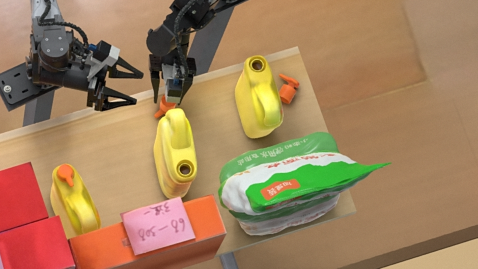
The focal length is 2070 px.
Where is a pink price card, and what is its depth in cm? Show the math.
Pixel: (164, 225)
Endpoints: (127, 234), (187, 217)
Size in pixels = √((187 − 127)² + (234 − 217)²) = 62 px
Actual size ≈ 13.1 cm
Distance = focal length × actual size / size in pixels = 2070 × 13.1 / 62 = 437.4 cm
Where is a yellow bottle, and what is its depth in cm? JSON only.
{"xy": [180, 143], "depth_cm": 430.1}
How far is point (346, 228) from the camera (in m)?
5.216
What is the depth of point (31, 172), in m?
4.101
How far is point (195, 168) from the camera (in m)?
4.301
